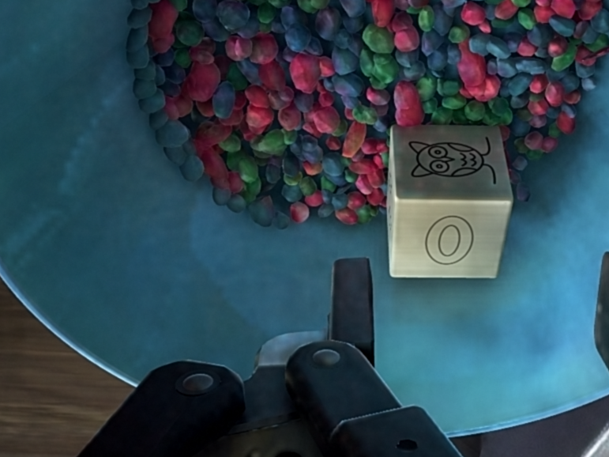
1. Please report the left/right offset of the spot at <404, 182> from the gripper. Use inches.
Left 0.5 inches
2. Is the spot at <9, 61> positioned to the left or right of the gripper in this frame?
Left
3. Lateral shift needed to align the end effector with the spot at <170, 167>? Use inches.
Left 2.9 inches
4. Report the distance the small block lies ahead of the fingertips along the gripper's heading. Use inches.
Roughly 1.6 inches
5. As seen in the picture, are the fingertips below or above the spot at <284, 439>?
Above
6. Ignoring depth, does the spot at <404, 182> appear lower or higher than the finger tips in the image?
Higher
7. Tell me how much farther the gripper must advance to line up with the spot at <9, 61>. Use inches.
Roughly 0.3 inches
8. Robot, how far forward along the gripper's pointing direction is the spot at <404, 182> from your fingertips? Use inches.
Roughly 1.8 inches
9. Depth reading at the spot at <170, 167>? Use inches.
Roughly 8.9 inches
